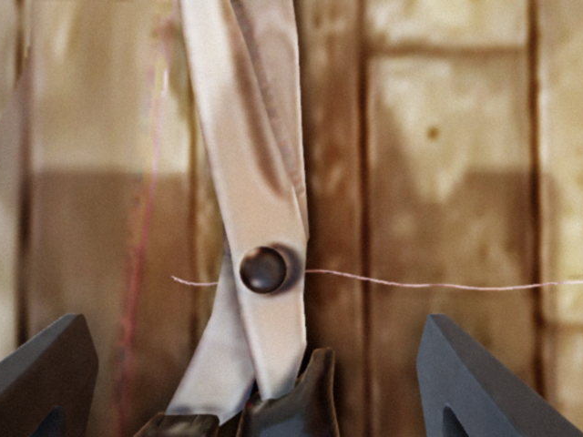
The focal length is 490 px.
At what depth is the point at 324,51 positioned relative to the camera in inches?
3.99

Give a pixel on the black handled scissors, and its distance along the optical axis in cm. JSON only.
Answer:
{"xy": [255, 123], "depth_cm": 9.3}

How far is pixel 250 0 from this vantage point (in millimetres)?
95

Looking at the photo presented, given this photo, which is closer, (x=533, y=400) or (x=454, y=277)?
(x=533, y=400)

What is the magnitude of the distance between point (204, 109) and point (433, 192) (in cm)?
4.9

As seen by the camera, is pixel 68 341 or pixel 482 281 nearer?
pixel 68 341

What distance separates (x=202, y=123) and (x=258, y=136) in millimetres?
11

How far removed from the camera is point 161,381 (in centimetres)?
10.0

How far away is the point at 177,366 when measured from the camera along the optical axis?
10.0cm

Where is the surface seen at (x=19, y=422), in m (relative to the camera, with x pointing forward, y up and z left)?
(0.064, -0.027, 0.036)

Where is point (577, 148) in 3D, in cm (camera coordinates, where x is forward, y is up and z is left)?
(10.2, 1.4, -5.9)

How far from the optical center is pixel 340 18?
0.333 feet

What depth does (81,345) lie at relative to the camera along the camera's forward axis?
0.083 m

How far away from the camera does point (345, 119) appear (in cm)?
10.1

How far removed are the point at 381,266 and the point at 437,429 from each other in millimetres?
32

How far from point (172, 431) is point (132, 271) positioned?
32 mm

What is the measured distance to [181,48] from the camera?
0.101 meters
